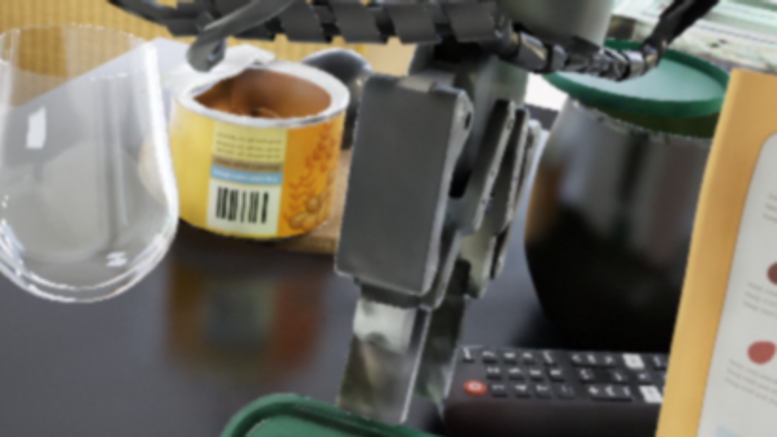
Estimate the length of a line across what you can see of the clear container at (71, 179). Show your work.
Actual size ≈ 12.2 cm
Edge pixels: (73, 25), (73, 302)
Size in pixels = 302 − 25 = 277 px
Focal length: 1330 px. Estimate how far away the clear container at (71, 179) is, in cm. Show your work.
Distance = focal length × actual size ÷ size in pixels = 1330 × 12.2 ÷ 277 = 58.6 cm
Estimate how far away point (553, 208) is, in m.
0.575
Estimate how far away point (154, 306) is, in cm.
59.4
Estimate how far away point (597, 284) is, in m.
0.569
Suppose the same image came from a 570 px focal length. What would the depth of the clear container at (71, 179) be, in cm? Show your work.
Distance = focal length × actual size ÷ size in pixels = 570 × 12.2 ÷ 277 = 25.1 cm
